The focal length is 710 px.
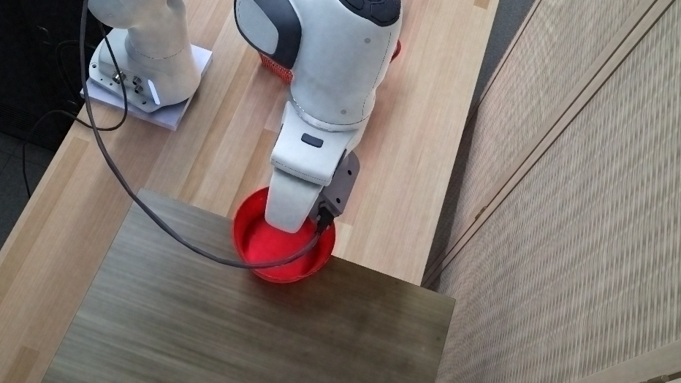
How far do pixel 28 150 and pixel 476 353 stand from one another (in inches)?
66.94

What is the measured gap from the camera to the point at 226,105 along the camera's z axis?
4.898ft

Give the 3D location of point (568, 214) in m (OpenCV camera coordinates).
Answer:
(0.265, 0.027, 0.833)

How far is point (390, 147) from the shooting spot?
150.3 cm

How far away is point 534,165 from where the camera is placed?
1.035 m

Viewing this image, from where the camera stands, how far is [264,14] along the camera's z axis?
2.181ft

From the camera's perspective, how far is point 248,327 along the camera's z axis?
0.832 m

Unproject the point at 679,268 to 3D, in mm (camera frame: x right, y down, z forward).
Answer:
(259, 59, 549)

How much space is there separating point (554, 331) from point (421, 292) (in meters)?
0.171

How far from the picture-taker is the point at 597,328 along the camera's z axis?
26.17 inches

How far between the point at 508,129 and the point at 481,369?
1.507 ft

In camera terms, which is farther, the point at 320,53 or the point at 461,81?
the point at 461,81

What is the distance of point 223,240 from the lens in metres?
0.872

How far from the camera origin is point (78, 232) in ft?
4.397

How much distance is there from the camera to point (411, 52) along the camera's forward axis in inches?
63.41

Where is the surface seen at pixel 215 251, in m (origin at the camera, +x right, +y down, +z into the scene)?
(-0.151, 0.073, 0.865)

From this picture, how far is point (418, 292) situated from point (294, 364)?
175mm

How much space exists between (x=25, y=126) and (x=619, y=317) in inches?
73.45

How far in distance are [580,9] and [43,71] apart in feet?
4.234

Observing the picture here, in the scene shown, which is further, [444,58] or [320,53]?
[444,58]

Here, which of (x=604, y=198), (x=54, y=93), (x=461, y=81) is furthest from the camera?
(x=54, y=93)

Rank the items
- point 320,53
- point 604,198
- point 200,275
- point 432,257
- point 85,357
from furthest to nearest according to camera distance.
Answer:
point 432,257, point 200,275, point 85,357, point 604,198, point 320,53

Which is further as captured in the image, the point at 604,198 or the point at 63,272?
the point at 63,272
